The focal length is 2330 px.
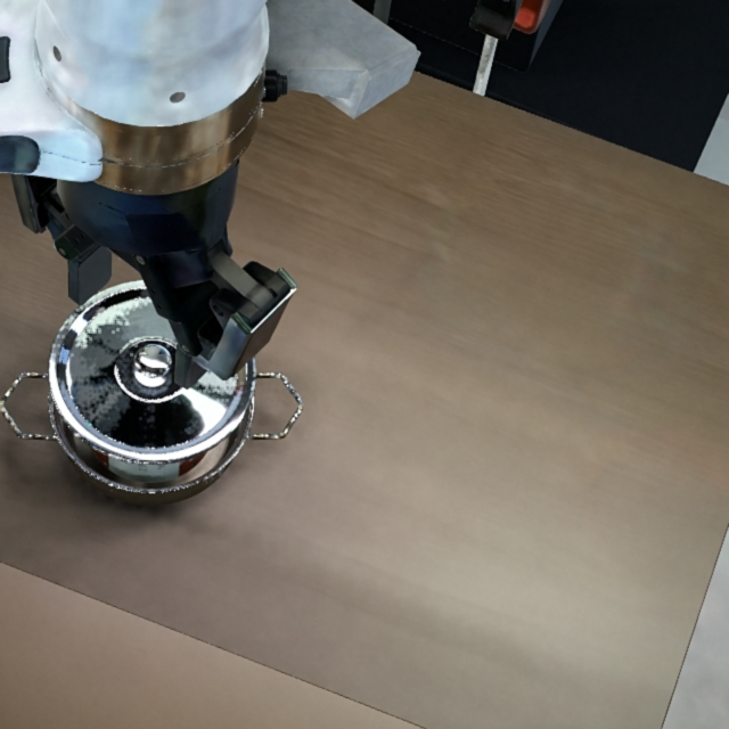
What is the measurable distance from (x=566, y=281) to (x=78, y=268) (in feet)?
0.96

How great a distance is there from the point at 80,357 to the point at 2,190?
15.0 centimetres

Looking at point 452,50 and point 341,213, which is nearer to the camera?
point 341,213

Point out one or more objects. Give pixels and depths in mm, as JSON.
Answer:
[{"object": "metal pot", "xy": [85, 464], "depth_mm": 1141}]

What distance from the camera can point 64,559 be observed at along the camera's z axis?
1118 millimetres

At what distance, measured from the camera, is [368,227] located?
122.2 cm

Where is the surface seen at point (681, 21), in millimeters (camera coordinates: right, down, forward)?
(271, -294, 1994)

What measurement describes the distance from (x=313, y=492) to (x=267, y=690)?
0.20m

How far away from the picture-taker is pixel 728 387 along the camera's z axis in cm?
119.7

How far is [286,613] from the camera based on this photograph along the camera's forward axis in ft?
3.66

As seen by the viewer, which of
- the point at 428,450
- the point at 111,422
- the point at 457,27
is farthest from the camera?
the point at 457,27

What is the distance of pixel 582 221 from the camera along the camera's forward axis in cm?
123.6

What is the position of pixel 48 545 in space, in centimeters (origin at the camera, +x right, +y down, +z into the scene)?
(-15.2, 8.7, 112.0)

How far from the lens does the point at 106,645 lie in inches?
37.97

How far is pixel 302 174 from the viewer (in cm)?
123.3

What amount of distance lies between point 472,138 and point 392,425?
0.592ft

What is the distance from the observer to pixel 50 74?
86.1 cm

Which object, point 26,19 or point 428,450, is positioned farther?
point 428,450
